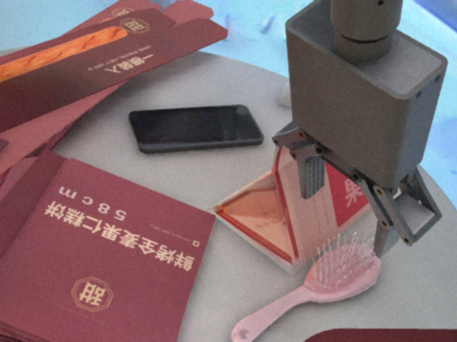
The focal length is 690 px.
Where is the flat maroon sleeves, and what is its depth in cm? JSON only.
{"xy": [66, 286], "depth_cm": 56.7}
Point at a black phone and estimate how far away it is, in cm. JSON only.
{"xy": [201, 133], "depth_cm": 77.8}
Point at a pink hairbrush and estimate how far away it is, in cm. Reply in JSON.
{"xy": [347, 275], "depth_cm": 63.5}
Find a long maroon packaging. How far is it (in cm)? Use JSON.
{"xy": [54, 121], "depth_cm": 71.6}
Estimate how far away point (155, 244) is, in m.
0.628
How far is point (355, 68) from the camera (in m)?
0.406
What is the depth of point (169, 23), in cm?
90.2
